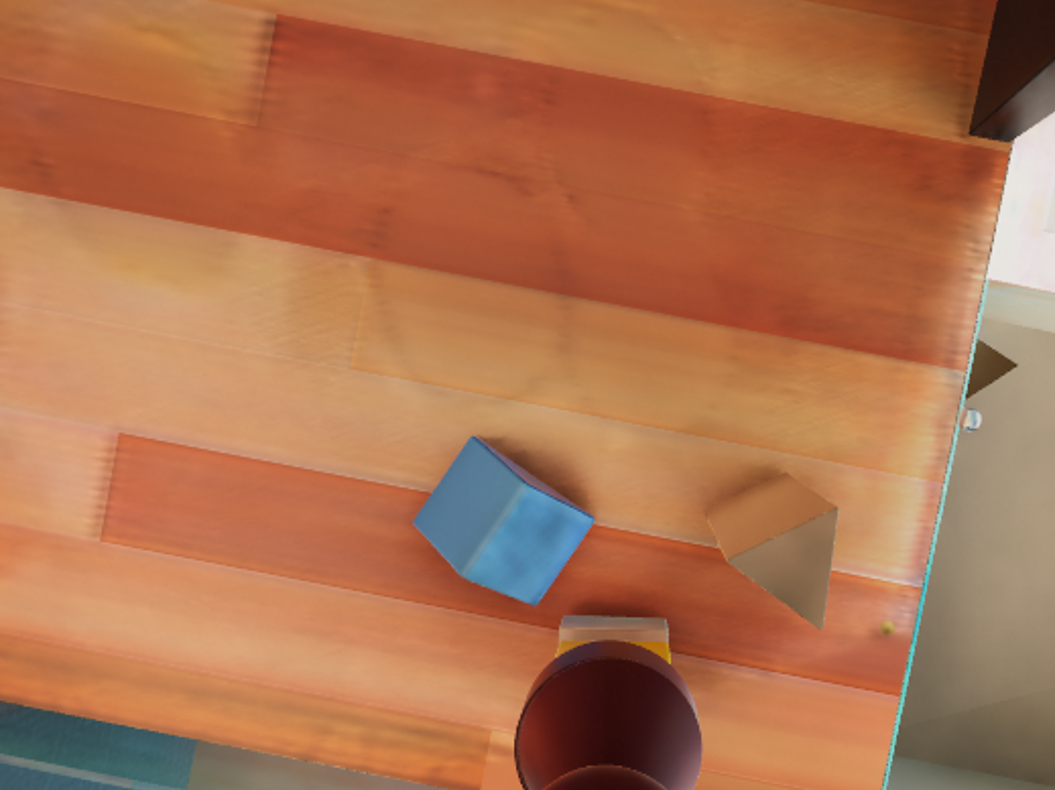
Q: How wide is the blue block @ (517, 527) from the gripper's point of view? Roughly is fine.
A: 0.04 meters
